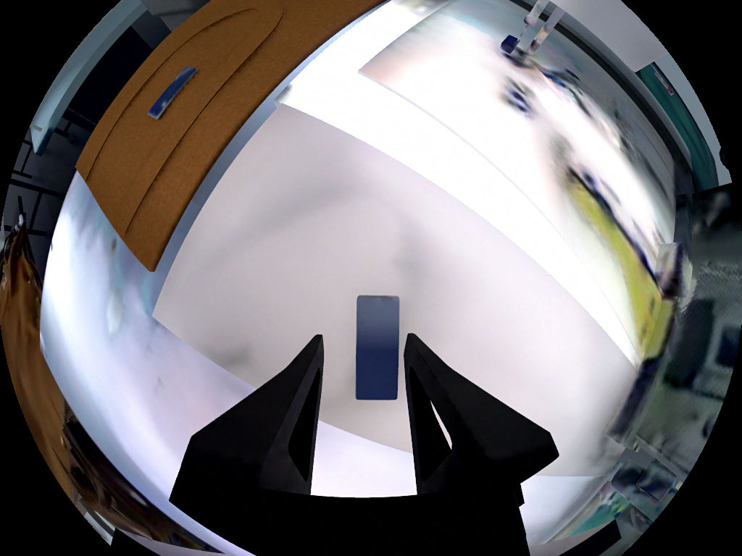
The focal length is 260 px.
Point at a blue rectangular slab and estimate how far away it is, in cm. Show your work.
Location: (376, 354)
Endpoints: (355, 348), (399, 348)
Apparent span = 399 - 355 = 44 px
Physical span: about 2.3 cm
Distance = focal length * physical span / apparent span = 260 * 2.3 / 44 = 13.6 cm
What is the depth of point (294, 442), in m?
0.08
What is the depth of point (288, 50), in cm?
14.3
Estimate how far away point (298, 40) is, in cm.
14.2
